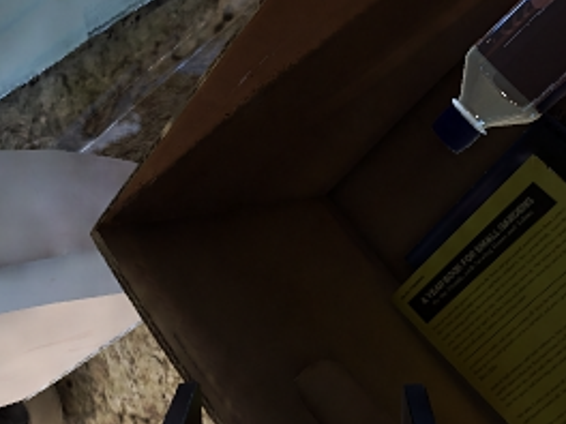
(1) what depth is the yellow book at (564,300) at
[A] 69 cm
[B] 48 cm
[C] 34 cm
[D] 24 cm
Solution: C
(2) Which object, the spot at pixel (262,367) or the spot at pixel (7,146), has more distance to the camera?
[A] the spot at pixel (262,367)
[B] the spot at pixel (7,146)
Solution: B
(3) How far away from the viewer does the spot at pixel (425,120) sit?
[A] 14 cm
[B] 24 cm
[C] 42 cm
Solution: C
(4) Depth reading at the spot at pixel (174,176)?
[A] 41 cm
[B] 15 cm
[C] 24 cm
[D] 9 cm
Solution: C
(5) Looking at this photo, would you say the spot at pixel (168,5) is nearer to the camera than the spot at pixel (245,255)?
[A] No
[B] Yes
Solution: A
(6) The spot at pixel (194,412) is how far from the camera?
[A] 16 cm
[B] 11 cm
Solution: A
